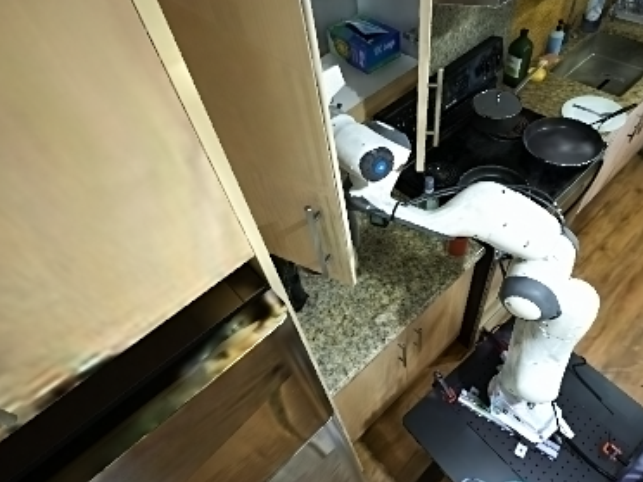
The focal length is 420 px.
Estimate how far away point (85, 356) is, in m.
0.51
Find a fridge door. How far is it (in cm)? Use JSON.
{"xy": [251, 408], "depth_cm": 68.7}
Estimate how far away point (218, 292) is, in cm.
65.6
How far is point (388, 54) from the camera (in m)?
1.26
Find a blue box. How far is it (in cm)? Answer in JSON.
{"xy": [370, 47], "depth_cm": 120.5}
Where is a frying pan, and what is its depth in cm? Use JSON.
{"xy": [545, 139], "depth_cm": 185.9}
